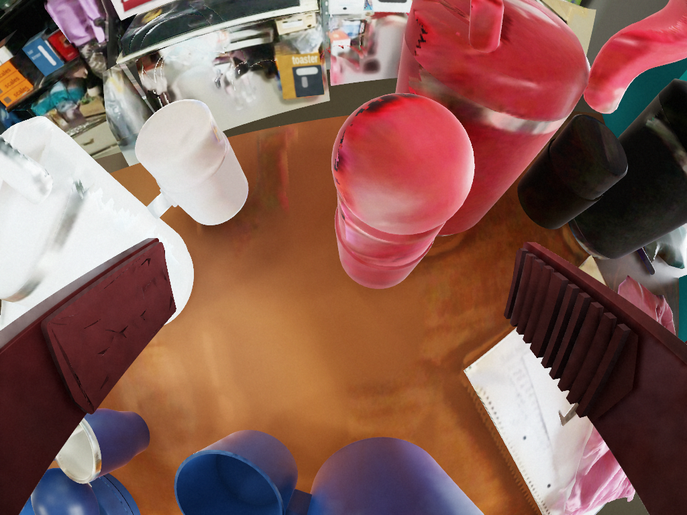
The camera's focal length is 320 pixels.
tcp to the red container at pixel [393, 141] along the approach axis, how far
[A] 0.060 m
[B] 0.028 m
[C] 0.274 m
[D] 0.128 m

A

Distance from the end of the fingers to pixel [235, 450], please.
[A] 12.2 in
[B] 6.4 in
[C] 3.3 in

B

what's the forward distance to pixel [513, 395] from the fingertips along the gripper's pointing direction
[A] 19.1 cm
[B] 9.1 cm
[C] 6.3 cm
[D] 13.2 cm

D

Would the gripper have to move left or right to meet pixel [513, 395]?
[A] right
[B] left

A

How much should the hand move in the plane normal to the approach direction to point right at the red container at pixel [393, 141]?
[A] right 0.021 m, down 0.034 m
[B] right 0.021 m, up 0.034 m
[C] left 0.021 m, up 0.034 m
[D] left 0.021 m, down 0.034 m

B

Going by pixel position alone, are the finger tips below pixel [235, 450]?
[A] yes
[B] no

B

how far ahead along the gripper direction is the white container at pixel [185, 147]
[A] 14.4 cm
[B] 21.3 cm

A

